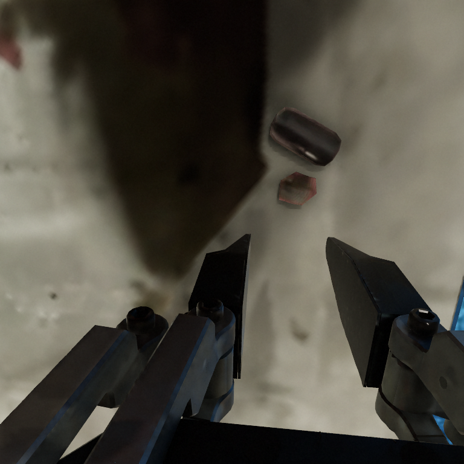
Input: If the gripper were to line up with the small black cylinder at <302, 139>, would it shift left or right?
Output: right
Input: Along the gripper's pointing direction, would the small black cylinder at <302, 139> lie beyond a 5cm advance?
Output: Yes.
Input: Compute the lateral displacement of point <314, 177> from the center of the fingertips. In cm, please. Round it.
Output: right 2
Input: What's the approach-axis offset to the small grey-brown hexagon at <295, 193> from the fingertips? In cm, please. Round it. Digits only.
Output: 8
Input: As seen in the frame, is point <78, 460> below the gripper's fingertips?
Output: Yes.
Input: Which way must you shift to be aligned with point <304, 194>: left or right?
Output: right
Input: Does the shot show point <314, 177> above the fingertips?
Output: Yes.
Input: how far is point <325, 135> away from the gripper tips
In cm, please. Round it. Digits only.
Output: 9
